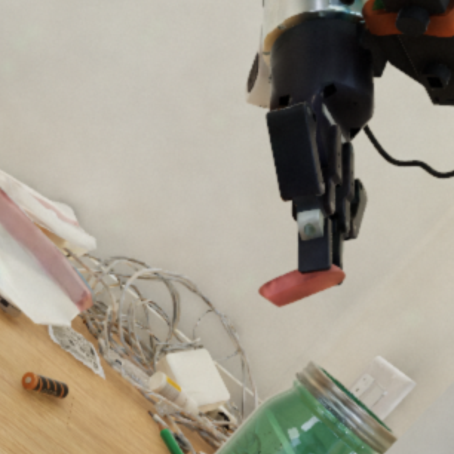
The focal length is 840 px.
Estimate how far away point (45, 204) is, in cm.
104.3
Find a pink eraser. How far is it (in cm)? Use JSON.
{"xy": [300, 288], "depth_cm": 56.1}
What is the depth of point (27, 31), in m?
1.05
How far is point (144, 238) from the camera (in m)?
1.11
